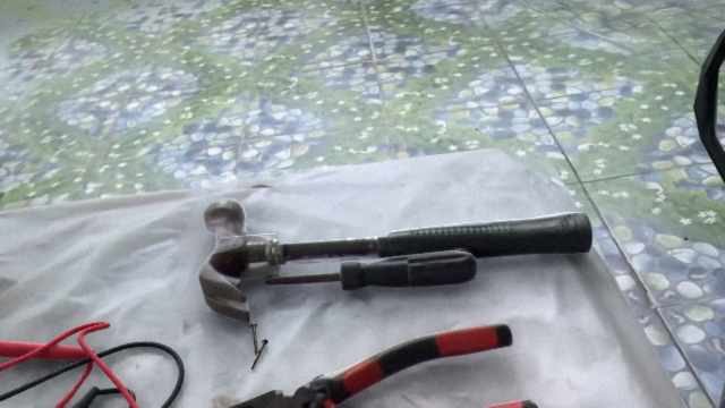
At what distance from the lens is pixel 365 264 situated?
445 millimetres

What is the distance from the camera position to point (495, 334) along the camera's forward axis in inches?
15.21

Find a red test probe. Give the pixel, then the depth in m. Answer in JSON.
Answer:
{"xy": [58, 349], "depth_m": 0.418}

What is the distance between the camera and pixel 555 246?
0.450 m

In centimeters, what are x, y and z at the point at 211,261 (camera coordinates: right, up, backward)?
(-9.9, -3.8, -44.7)

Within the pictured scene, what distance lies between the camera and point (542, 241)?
1.473 feet

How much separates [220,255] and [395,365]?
14.4 centimetres

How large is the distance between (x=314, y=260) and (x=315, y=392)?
0.109 metres

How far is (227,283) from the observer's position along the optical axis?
428 mm

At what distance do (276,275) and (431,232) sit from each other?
0.354 ft

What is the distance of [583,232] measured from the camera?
0.446 m

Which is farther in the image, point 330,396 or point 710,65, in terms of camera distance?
point 330,396

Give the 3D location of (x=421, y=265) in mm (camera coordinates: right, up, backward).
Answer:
(38, -40, -436)

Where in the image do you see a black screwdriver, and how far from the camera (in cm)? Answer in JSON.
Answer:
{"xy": [414, 268], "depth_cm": 43.6}

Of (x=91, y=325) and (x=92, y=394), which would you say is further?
(x=91, y=325)

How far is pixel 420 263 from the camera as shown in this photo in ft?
1.434

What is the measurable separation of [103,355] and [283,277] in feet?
0.394

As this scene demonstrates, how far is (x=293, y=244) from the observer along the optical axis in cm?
46.2

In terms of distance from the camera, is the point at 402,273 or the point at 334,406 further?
the point at 402,273
